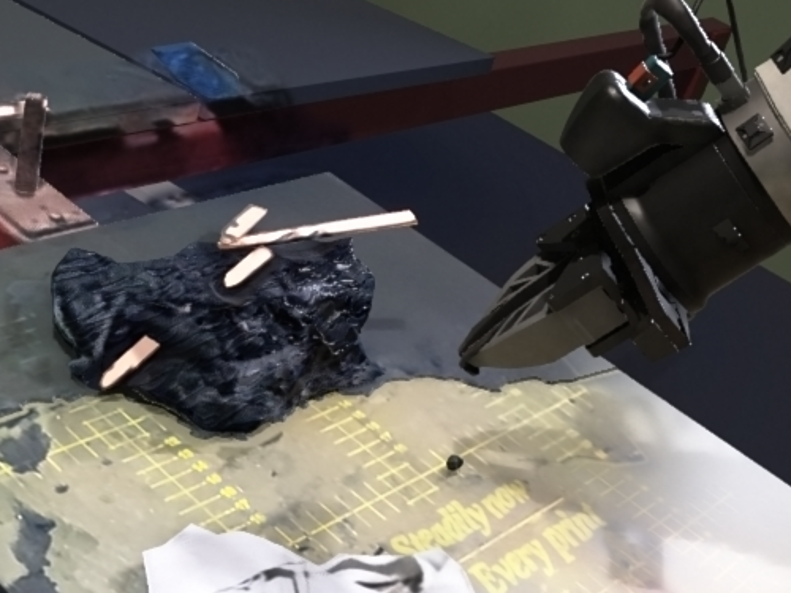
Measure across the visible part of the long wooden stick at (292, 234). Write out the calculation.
Physical span ~ 10.9 cm
Endpoints: (218, 245), (414, 217)
Span in the image = sqrt((414 - 218)**2 + (245 - 217)**2) = 198 px
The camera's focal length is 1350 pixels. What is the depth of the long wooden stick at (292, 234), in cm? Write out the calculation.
Distance = focal length * physical span / span in the image = 1350 * 10.9 / 198 = 74.3 cm
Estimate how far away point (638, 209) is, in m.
0.597
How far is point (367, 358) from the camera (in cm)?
71.6
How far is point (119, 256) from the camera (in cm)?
75.5
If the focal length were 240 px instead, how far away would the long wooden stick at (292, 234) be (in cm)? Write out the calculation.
Distance = focal length * physical span / span in the image = 240 * 10.9 / 198 = 13.2 cm
